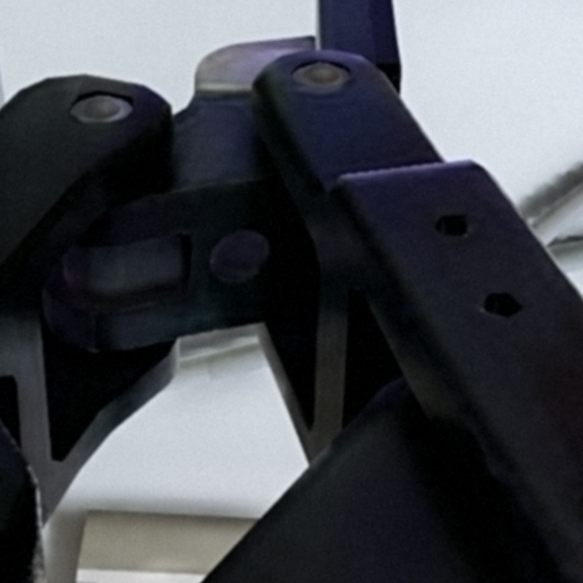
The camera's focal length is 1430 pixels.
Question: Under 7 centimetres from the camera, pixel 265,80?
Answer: no

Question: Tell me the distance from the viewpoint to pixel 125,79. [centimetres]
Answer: 37.3 centimetres

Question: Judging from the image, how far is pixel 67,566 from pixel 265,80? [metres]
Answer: 0.378 metres

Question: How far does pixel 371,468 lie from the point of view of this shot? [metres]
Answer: 0.087 metres

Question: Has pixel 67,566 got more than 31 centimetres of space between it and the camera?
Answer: yes

